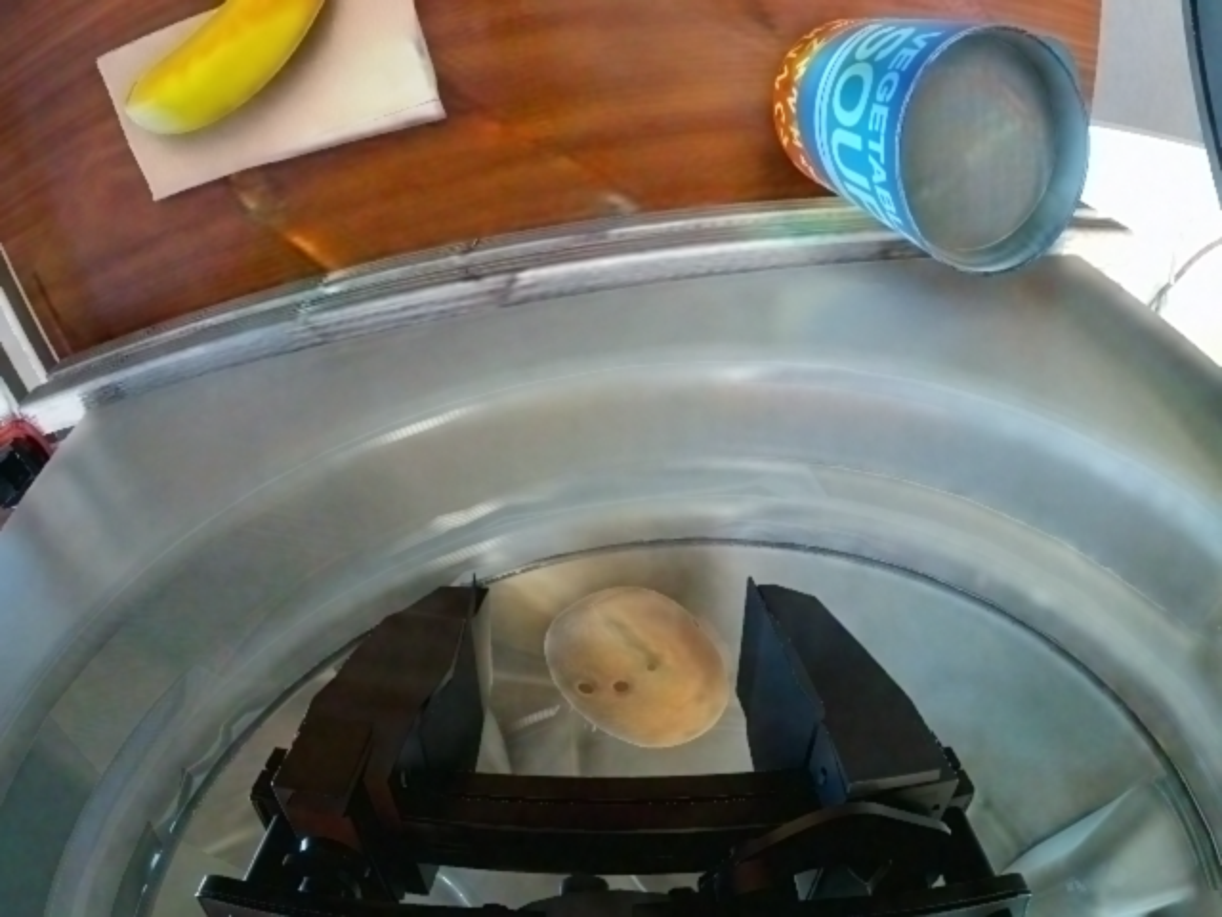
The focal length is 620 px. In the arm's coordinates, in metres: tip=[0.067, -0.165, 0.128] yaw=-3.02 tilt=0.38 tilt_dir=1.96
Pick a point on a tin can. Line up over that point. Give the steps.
Tin can: at (818, 115)
Spot straight below the gripper: (590, 448)
Error right in the picture ≈ 0.068 m
Error up in the picture ≈ 0.073 m
Picture right, in the arm's axes = (cos(yaw), sin(yaw)) = (cos(-3.02), sin(-3.02)) = (-0.993, -0.121)
Picture up, in the arm's axes = (-sin(yaw), cos(yaw)) = (0.121, -0.993)
Move = error right × picture right + error up × picture up = 0.068 × (-0.993, -0.121) + 0.073 × (0.121, -0.993) = (-0.059, -0.081) m
New position = tip + move = (0.067, -0.165) + (-0.059, -0.081) = (0.008, -0.246) m
Distance to move = √((-0.059)² + (-0.081)²) = 0.100 m
Lined up before the move (within 0.02 m)? 0.100 ≥ 0.02, so no
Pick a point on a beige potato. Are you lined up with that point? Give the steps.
Beige potato: at (606, 675)
Spot straight below the gripper: (590, 448)
Error right in the picture ≈ -0.001 m
Error up in the picture ≈ -0.032 m
Picture right, in the arm's axes = (cos(yaw), sin(yaw)) = (cos(-3.02), sin(-3.02)) = (-0.993, -0.121)
Picture up, in the arm's axes = (-sin(yaw), cos(yaw)) = (0.121, -0.993)
Move = error right × picture right + error up × picture up = -0.001 × (-0.993, -0.121) + (-0.032) × (0.121, -0.993) = (-0.003, 0.032) m
New position = tip + move = (0.067, -0.165) + (-0.003, 0.032) = (0.064, -0.133) m
Distance to move = √((-0.003)² + 0.032²) = 0.032 m
Lined up (within 0.02 m)? 0.032 ≥ 0.02, so no
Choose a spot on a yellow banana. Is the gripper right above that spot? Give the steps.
Yellow banana: at (191, 92)
Spot straight below the gripper: (590, 448)
Error right in the picture ≈ -0.107 m
Error up in the picture ≈ 0.094 m
Picture right, in the arm's axes = (cos(yaw), sin(yaw)) = (cos(-3.02), sin(-3.02)) = (-0.993, -0.121)
Picture up, in the arm's axes = (-sin(yaw), cos(yaw)) = (0.121, -0.993)
Move = error right × picture right + error up × picture up = -0.107 × (-0.993, -0.121) + 0.094 × (0.121, -0.993) = (0.118, -0.080) m
New position = tip + move = (0.067, -0.165) + (0.118, -0.080) = (0.185, -0.245) m
Distance to move = √(0.118² + (-0.080)²) = 0.143 m
Lined up (within 0.02 m)? 0.143 ≥ 0.02, so no
